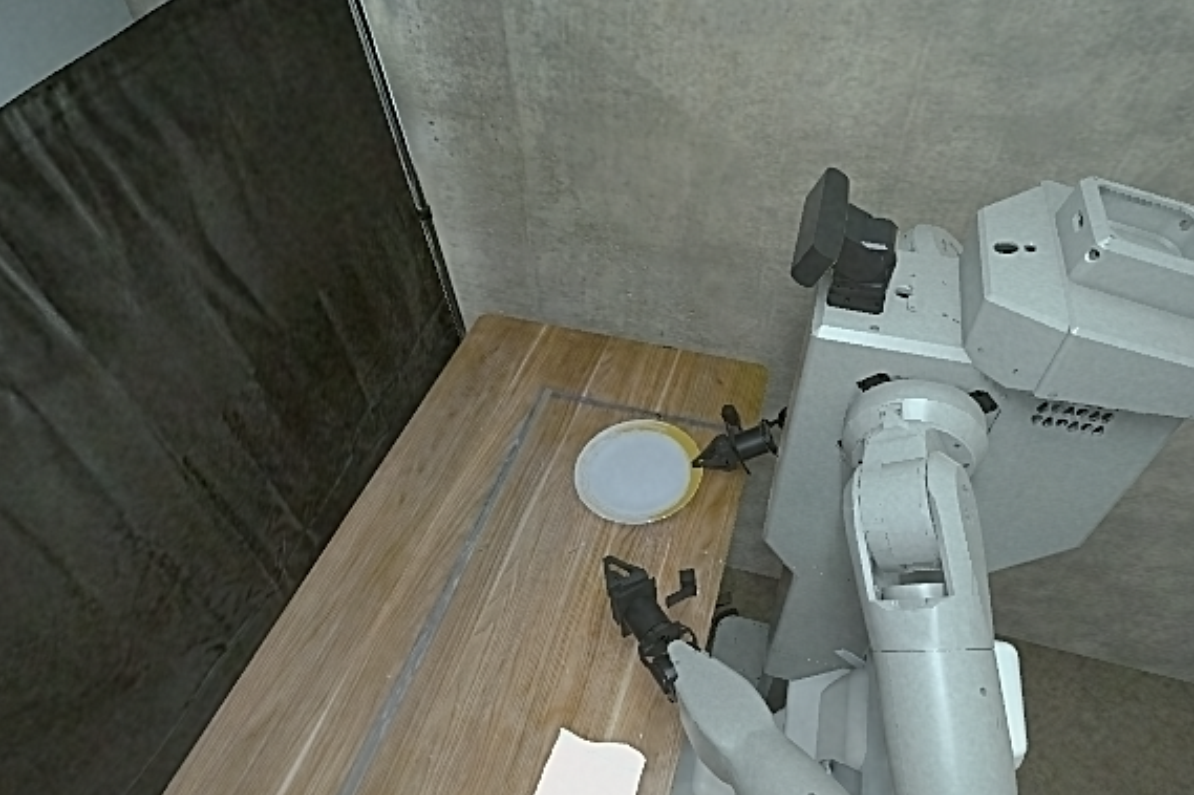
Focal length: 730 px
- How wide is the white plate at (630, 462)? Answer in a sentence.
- It measures about 0.26 m.
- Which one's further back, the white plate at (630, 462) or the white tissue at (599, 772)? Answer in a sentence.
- The white plate is deeper.
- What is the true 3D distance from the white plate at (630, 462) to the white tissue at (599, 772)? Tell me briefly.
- Approximately 0.61 m.
